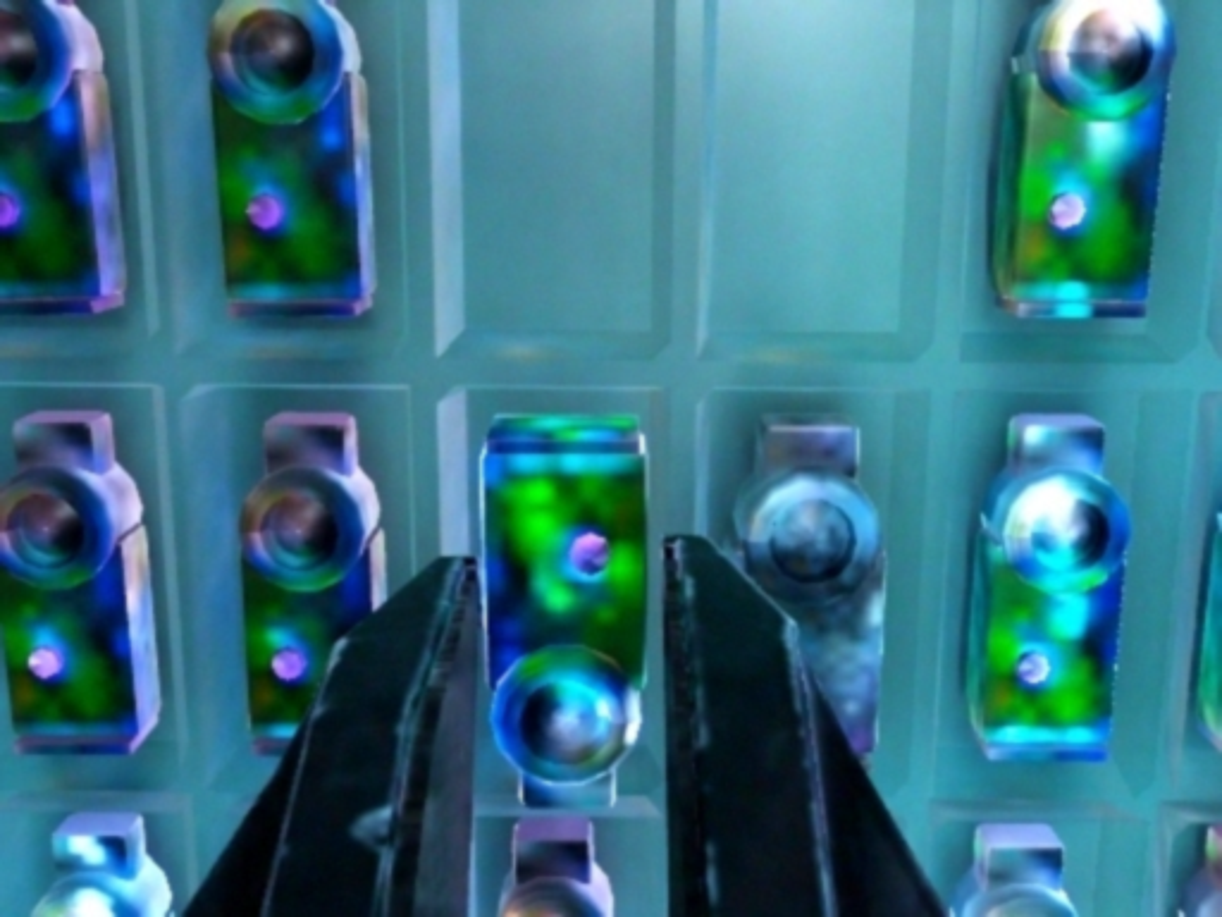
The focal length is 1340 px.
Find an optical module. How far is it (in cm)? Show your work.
Position in the image: (583, 576)
Opposite edges: (564, 415), (564, 809)
Size in the image = 809 - 415 = 394 px
Real size: about 3.3 cm
Distance = focal length * real size / size in the image = 1340 * 3.3 / 394 = 11.2 cm
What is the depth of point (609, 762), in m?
0.107
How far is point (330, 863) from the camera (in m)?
0.071
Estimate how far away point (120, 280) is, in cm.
12.7
